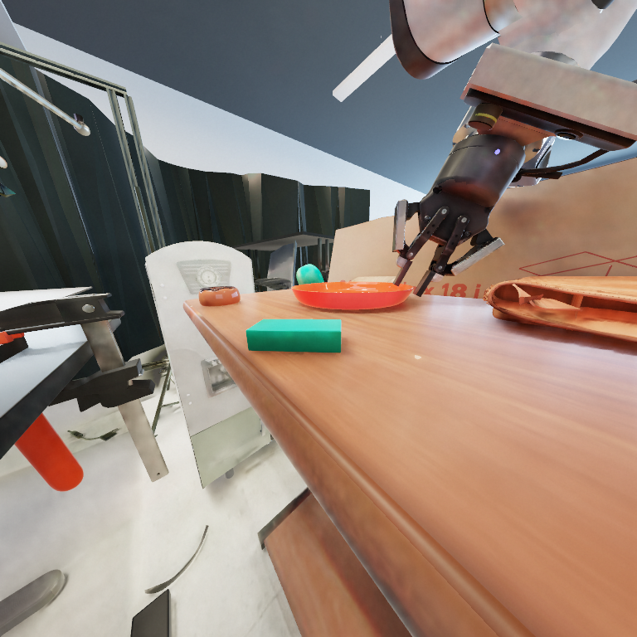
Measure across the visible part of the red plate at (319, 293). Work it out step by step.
Real size ≈ 14.8 cm
Edge pixels: (295, 295), (408, 295)
Size in pixels = 408 - 295 = 113 px
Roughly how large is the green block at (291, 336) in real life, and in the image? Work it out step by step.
Real size ≈ 6.0 cm
Edge pixels: (246, 336), (341, 336)
Size in pixels = 341 - 246 = 95 px
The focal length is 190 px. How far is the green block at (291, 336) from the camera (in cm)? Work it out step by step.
Depth = focal length * real size / size in pixels = 190 * 6.0 / 95 = 12.0 cm
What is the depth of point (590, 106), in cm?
13.0
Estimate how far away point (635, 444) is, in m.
0.054
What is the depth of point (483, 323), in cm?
16.7
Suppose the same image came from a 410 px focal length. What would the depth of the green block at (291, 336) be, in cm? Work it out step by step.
Depth = focal length * real size / size in pixels = 410 * 6.0 / 95 = 25.9 cm
